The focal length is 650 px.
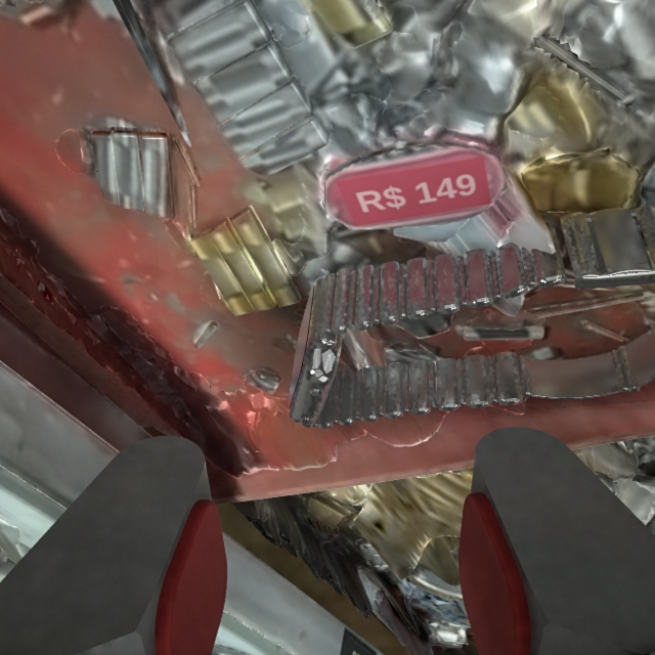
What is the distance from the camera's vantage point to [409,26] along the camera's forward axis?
0.413 ft

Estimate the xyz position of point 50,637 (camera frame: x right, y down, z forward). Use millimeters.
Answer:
(-41, 46, 97)

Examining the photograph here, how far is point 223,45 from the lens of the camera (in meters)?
0.131

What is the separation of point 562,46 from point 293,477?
0.145 m

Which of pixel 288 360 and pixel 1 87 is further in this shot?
pixel 288 360

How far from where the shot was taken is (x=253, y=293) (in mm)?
178

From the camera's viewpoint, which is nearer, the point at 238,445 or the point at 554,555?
the point at 554,555

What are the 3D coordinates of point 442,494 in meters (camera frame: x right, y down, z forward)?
(0.041, 0.060, 0.234)

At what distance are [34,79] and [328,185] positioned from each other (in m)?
0.070

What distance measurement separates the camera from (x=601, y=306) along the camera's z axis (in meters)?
0.168

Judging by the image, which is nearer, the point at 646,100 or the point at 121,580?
the point at 121,580

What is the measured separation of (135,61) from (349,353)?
8.8cm

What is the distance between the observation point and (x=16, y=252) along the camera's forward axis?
18.6cm

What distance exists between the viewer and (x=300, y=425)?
0.709ft

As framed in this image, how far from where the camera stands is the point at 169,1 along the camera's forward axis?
0.129m

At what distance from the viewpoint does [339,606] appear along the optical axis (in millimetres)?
387

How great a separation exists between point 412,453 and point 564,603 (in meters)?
0.097
